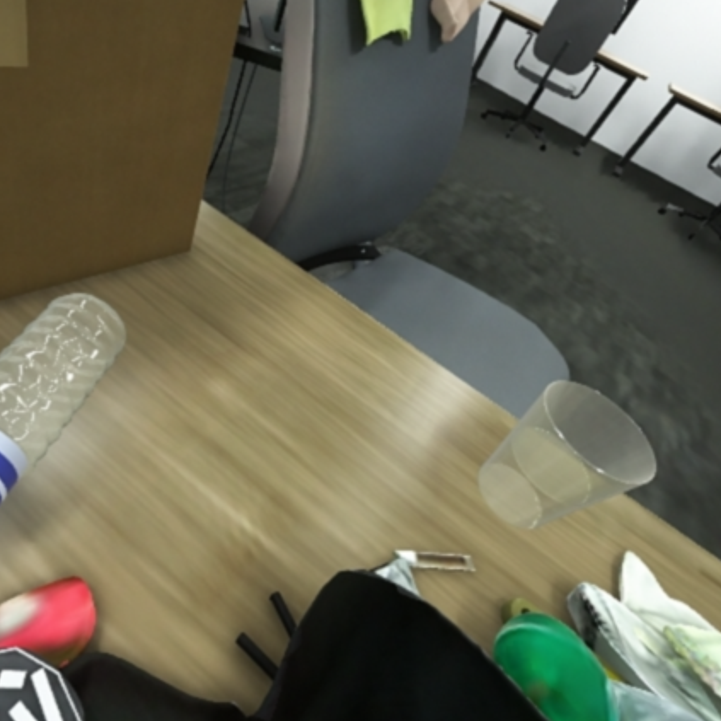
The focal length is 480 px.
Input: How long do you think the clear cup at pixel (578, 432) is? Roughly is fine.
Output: 12 centimeters
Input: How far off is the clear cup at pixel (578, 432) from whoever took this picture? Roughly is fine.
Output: 40 centimeters
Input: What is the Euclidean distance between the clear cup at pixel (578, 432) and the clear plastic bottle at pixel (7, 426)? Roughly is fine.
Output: 42 centimeters
